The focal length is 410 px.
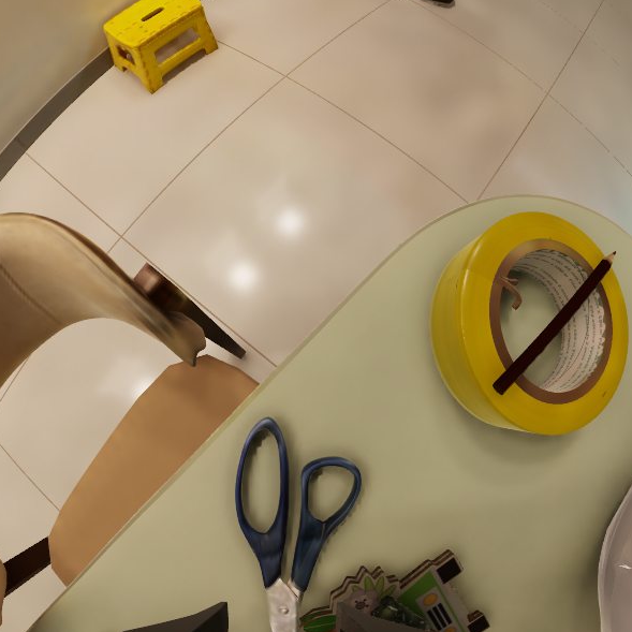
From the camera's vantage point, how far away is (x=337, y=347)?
8.47 inches

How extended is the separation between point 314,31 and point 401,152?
1.813ft

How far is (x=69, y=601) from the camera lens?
6.85 inches

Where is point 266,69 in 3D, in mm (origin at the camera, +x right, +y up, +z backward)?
(-139, 767, -1090)

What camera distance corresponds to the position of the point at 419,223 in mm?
1037

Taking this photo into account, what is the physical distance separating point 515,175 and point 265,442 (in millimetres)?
1211

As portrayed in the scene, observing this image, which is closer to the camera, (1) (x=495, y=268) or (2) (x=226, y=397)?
(1) (x=495, y=268)

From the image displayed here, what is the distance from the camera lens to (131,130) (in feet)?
3.349

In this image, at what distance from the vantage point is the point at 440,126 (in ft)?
3.615

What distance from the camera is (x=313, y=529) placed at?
0.190 m

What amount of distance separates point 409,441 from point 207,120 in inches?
43.42

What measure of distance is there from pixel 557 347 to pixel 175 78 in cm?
127.1

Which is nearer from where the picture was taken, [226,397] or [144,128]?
[226,397]

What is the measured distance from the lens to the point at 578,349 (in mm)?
208

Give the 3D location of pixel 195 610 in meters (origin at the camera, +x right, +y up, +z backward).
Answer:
(-0.067, -0.169, -0.183)

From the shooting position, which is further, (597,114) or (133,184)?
(597,114)

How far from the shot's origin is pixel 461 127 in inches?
43.69
